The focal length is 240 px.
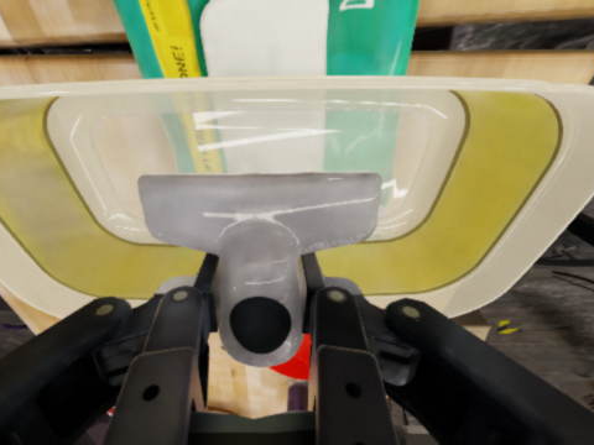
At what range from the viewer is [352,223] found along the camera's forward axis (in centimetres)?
8.9

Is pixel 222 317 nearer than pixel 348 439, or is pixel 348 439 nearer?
pixel 348 439

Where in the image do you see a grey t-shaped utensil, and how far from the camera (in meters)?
[267, 244], 0.083 meters

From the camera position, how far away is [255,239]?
8.3 centimetres

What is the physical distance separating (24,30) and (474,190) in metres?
0.30

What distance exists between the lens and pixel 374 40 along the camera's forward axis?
0.402 feet

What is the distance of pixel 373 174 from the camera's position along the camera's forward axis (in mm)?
88

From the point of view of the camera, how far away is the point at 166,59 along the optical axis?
0.390 ft

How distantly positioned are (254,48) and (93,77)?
0.14 metres

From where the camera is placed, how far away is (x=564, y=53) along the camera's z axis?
16.6 centimetres

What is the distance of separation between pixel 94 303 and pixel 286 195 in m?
0.07

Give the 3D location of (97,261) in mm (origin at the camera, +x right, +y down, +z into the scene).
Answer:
(-126, 24, 135)

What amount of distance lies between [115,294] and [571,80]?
303 mm

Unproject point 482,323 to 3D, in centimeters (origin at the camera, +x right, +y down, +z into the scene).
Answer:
(92.6, 52.2, 139.1)

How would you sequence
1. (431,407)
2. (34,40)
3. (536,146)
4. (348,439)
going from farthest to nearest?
(34,40)
(536,146)
(431,407)
(348,439)

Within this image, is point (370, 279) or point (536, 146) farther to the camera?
point (370, 279)

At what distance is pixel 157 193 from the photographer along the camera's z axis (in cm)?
8.0

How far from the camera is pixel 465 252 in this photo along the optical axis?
0.481 feet
